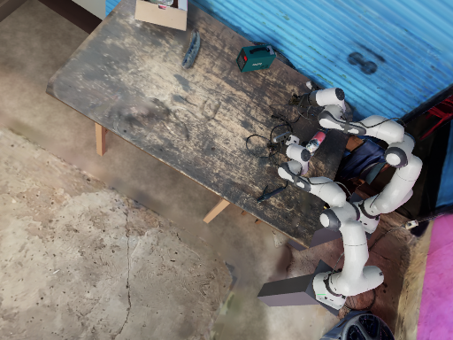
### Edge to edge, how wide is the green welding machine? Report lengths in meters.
0.17 meters

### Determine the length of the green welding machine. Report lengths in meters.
0.28 meters

